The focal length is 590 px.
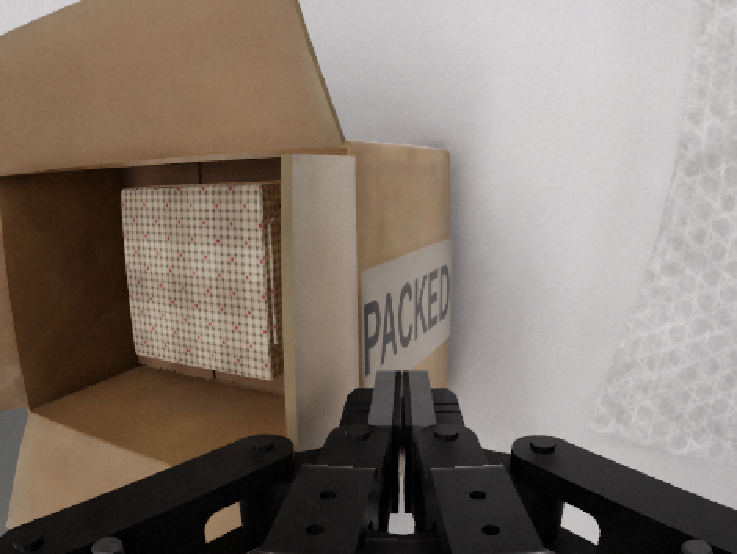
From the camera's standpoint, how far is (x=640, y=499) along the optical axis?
0.275 feet

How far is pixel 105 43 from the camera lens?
0.18 m

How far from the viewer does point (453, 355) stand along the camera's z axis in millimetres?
291

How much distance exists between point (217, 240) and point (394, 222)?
0.12 meters

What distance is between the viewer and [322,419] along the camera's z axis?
0.489ft

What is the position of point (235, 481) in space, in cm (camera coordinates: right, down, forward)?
(-2.3, 3.5, 9.5)

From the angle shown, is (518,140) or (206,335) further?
(206,335)

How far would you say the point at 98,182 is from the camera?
345 millimetres

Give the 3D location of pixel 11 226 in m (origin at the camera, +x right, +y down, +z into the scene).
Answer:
(-0.201, -0.030, 0.289)

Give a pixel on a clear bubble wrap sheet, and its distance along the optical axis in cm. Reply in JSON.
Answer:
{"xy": [640, 427], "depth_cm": 24.5}

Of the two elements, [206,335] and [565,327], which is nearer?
[565,327]

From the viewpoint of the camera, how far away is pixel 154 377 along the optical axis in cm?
36.7

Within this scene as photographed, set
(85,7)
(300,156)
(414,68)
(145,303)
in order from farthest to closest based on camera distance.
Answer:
(145,303) > (414,68) > (85,7) > (300,156)

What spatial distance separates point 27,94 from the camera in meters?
0.22

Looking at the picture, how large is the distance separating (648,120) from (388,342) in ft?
0.49

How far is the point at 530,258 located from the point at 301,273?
0.16m

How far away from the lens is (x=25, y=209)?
0.30 meters

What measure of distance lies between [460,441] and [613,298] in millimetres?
173
